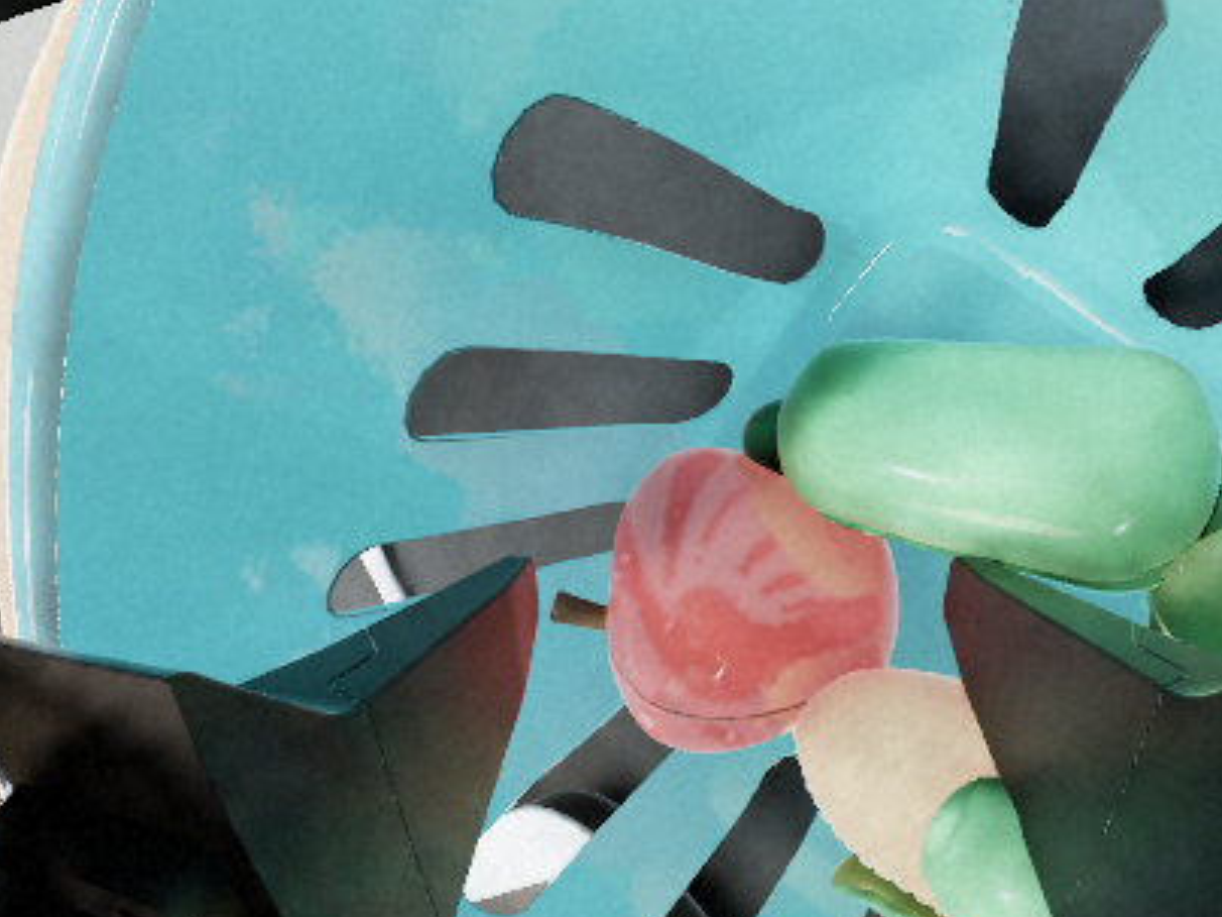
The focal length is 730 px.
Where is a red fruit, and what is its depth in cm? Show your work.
Pixel: (712, 522)
Endpoints: (644, 730), (813, 508)
Size in pixels = √((813 − 644)² + (730 − 508)²) = 279 px
Real size ≈ 4.6 cm
Depth = focal length × real size / size in pixels = 730 × 4.6 / 279 = 12.0 cm
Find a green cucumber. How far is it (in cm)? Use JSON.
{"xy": [1026, 440], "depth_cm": 9.7}
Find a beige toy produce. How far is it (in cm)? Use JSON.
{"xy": [866, 727], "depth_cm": 10.0}
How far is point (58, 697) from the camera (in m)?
0.036
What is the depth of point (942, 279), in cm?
13.2
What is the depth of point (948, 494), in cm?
10.1
